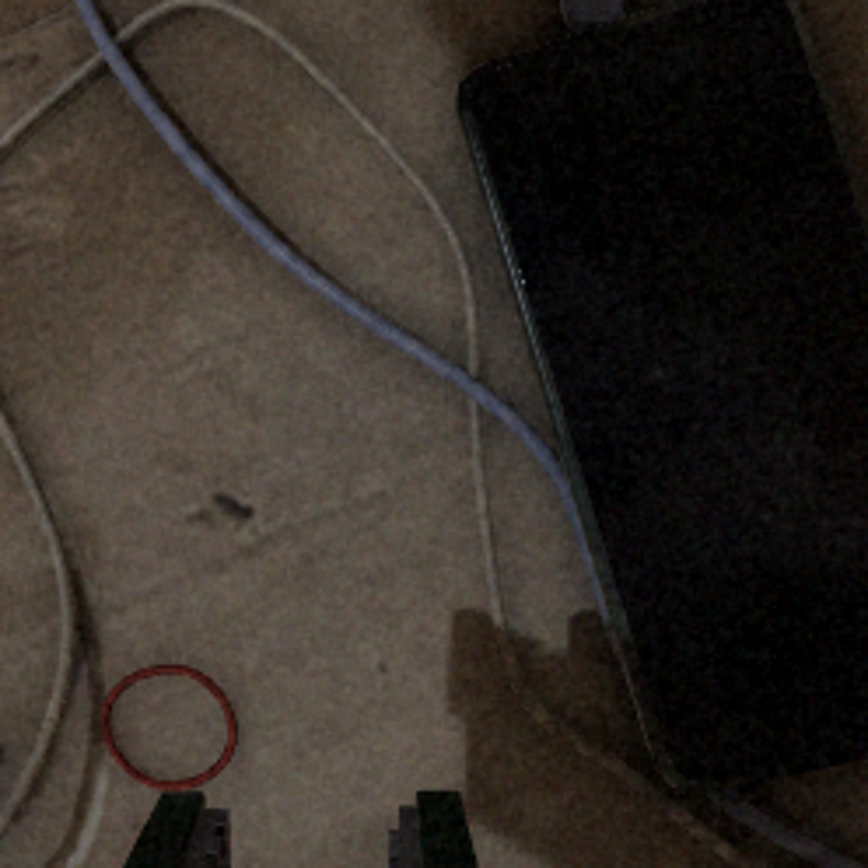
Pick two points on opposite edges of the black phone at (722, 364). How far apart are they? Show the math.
Physical size: about 16.6 cm
Edges: (610, 21), (853, 762)
Size in pixels = sqrt((853 - 610)^2 + (762 - 21)^2) = 780 px
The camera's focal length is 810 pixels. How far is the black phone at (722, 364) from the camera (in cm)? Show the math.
Distance = focal length * physical size / size in pixels = 810 * 16.6 / 780 = 17.2 cm
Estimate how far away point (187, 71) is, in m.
0.202
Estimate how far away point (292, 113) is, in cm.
19.9
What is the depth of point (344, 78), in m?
0.198
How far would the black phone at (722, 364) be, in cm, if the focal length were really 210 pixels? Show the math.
Distance = focal length * physical size / size in pixels = 210 * 16.6 / 780 = 4.5 cm
